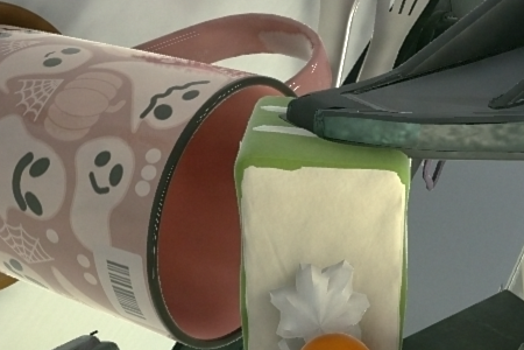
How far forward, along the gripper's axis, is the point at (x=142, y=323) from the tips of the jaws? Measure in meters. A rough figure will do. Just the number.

0.06

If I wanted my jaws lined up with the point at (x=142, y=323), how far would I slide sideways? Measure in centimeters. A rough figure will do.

left 6

